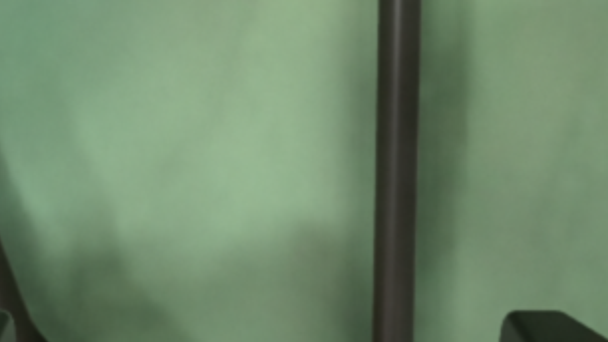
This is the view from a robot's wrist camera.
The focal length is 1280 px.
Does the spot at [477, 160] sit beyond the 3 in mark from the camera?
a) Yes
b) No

a

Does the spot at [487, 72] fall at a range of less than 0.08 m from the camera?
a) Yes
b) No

b

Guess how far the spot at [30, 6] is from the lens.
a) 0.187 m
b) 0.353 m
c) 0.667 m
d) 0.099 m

a

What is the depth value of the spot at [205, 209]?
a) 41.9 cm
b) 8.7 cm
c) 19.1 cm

c

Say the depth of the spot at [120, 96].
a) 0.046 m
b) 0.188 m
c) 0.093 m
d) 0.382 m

b

